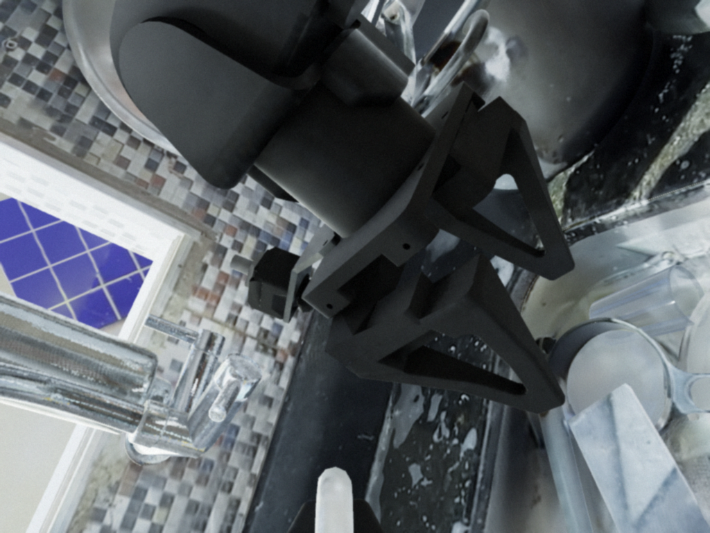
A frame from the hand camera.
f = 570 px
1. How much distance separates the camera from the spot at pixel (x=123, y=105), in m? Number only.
0.503
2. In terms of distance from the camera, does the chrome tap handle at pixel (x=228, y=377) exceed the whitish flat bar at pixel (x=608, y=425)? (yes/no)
no
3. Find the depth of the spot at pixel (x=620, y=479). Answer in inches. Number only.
16.6
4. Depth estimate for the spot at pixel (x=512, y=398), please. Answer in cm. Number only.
21.9
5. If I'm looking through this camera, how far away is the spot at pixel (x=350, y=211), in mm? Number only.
208
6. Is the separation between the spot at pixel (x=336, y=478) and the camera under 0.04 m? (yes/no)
no
